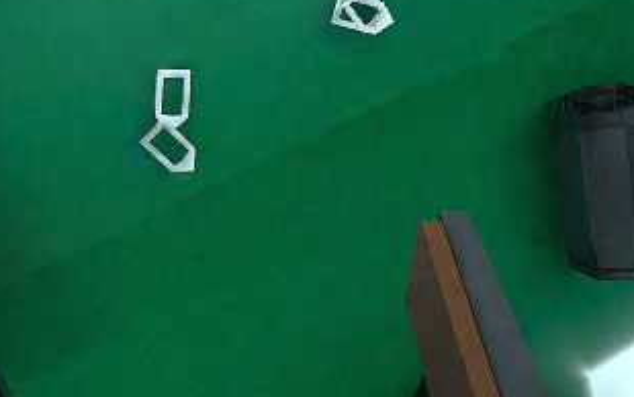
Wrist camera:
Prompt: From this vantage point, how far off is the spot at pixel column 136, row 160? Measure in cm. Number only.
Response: 34.5

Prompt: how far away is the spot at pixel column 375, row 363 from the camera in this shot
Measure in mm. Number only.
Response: 438

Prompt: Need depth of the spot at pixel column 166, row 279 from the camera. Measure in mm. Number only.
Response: 382

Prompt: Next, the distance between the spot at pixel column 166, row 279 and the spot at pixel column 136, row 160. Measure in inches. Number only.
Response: 2.2

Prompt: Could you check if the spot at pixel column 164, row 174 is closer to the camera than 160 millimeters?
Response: no

